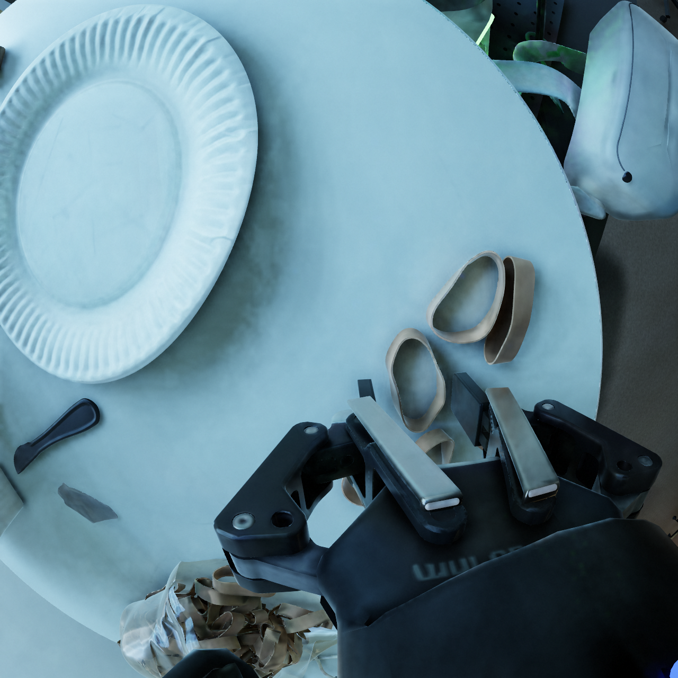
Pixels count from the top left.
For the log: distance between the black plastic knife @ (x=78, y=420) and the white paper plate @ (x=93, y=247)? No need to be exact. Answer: ~12 centimeters.
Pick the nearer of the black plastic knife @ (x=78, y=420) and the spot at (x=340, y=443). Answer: The spot at (x=340, y=443).
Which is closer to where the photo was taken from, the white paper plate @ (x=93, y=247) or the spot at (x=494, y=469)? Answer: The spot at (x=494, y=469).
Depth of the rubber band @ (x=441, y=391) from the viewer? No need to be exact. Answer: ~17 centimeters.
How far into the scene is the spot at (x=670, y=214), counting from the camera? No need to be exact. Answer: ~13 centimeters.
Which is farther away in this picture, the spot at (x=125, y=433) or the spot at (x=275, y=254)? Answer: The spot at (x=125, y=433).
